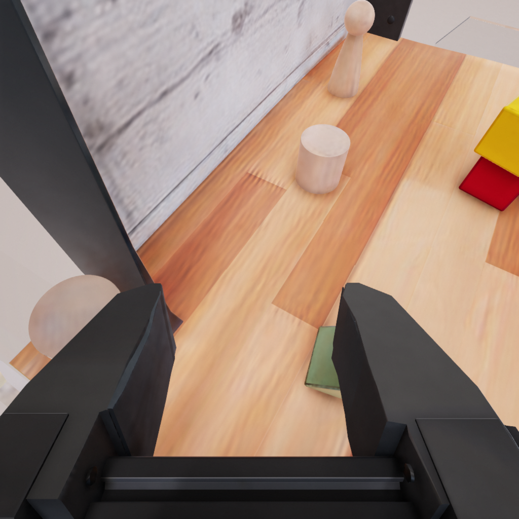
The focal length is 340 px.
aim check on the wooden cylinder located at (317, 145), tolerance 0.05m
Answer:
Yes.
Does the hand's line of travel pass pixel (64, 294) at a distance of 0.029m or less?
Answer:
No.
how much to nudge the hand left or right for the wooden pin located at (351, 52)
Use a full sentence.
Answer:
The off-center distance of the wooden pin located at (351, 52) from the gripper centerline is 0.068m right.
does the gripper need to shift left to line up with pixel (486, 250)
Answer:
No.
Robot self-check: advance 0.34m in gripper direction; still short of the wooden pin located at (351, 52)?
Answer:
No.
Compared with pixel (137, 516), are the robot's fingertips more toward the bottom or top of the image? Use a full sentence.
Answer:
The robot's fingertips are closer to the top edge than pixel (137, 516).
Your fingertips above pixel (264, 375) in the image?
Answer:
Yes.
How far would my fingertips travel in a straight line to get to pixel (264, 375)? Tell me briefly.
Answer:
Pixel (264, 375) lies roughly 0.076m from the fingertips.
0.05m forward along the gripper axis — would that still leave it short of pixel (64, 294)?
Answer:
No.
